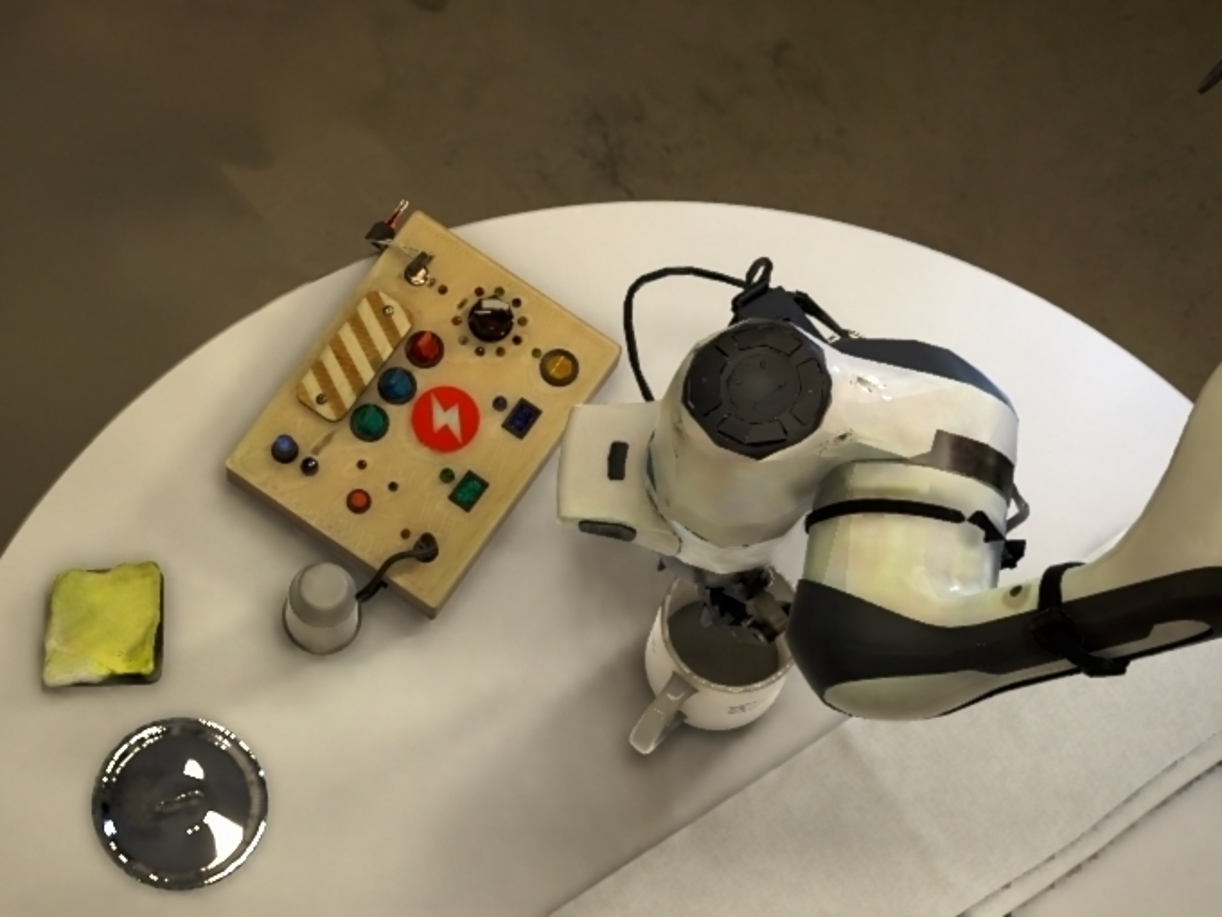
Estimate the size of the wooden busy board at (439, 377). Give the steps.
Real span ~ 20.0 cm
Edges: (325, 548), (511, 271)
Span in the image = sqrt((511 - 325)**2 + (548 - 271)**2) = 334 px
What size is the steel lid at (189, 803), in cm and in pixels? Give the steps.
Real span ~ 10.0 cm
Edges: (92, 803), (267, 803)
Span in the image = 267 - 92 = 175 px
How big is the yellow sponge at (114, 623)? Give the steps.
Real span ~ 6.7 cm
Edges: (46, 623), (163, 623)
Span in the image = 163 - 46 = 117 px
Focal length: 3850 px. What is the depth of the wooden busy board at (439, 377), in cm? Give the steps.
Depth = focal length * real span / span in the image = 3850 * 20.0 / 334 = 230.5 cm
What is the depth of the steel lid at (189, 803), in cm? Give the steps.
Depth = focal length * real span / span in the image = 3850 * 10.0 / 175 = 220.0 cm
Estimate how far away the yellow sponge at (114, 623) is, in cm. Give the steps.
Depth = focal length * real span / span in the image = 3850 * 6.7 / 117 = 220.5 cm
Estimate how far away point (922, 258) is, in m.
2.32
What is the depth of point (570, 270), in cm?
230.3
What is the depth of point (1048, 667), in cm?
182.6
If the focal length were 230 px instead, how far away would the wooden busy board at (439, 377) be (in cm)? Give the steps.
Depth = focal length * real span / span in the image = 230 * 20.0 / 334 = 13.8 cm
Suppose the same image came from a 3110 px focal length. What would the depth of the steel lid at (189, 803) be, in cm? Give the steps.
Depth = focal length * real span / span in the image = 3110 * 10.0 / 175 = 177.7 cm
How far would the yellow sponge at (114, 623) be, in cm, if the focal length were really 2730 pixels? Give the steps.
Depth = focal length * real span / span in the image = 2730 * 6.7 / 117 = 156.3 cm
